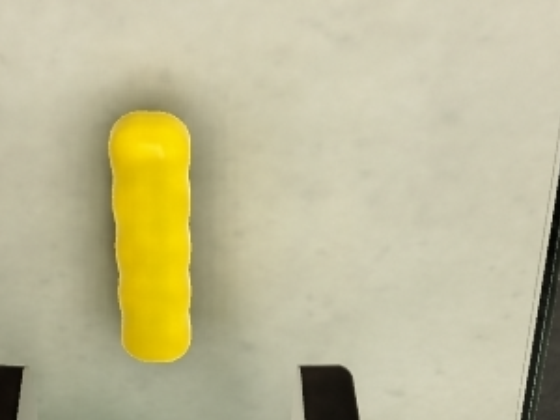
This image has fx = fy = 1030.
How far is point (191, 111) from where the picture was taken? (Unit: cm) 16.4
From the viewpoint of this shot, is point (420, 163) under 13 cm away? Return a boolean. False
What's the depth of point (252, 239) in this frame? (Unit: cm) 18.2
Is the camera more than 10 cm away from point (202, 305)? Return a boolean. True
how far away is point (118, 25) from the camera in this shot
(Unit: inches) 6.0
